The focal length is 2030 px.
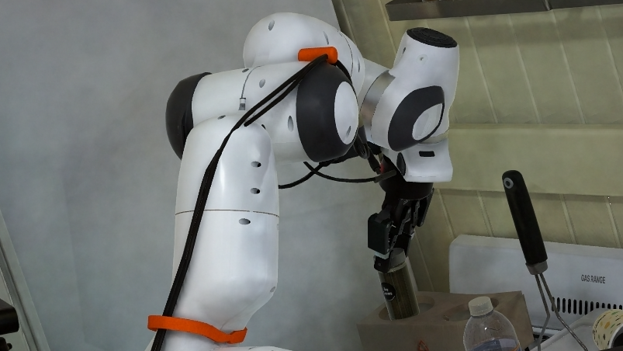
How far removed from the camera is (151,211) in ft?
9.10

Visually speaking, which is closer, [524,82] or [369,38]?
[524,82]

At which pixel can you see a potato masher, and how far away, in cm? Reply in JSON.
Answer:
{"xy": [530, 231], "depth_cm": 245.5}

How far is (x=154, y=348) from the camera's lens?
6.938 feet

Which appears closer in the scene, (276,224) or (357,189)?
(276,224)

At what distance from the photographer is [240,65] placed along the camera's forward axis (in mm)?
2865

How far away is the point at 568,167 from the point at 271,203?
795 millimetres

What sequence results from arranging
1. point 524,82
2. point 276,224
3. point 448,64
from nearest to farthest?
point 276,224 < point 448,64 < point 524,82

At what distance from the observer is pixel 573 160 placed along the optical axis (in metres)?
2.81

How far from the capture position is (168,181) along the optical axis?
279.2 cm

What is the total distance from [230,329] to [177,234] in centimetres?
11.8

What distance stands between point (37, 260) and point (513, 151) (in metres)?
0.70

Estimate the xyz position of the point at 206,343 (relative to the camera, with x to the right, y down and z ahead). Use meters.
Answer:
(-0.110, 0.176, 2.133)

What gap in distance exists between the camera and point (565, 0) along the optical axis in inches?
102.22

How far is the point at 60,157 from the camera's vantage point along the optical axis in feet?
8.79

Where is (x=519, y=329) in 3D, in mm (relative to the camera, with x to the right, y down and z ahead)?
(284, 210, 2769)

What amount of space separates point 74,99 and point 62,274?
0.23 meters

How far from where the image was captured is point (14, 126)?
2634 millimetres
